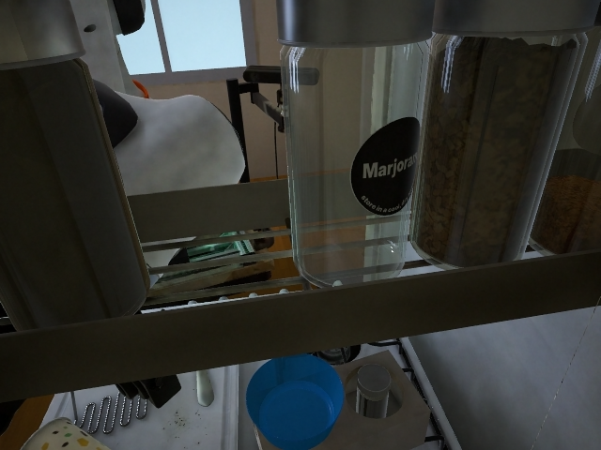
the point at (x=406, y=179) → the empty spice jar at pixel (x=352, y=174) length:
0.019 meters
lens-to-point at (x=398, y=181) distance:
0.115 meters
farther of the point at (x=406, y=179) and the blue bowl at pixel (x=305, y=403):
the blue bowl at pixel (x=305, y=403)
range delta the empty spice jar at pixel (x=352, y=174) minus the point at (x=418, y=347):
-0.708 meters
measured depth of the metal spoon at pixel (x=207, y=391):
0.606 meters
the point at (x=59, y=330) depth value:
0.105 meters
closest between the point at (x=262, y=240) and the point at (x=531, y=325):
the point at (x=531, y=325)
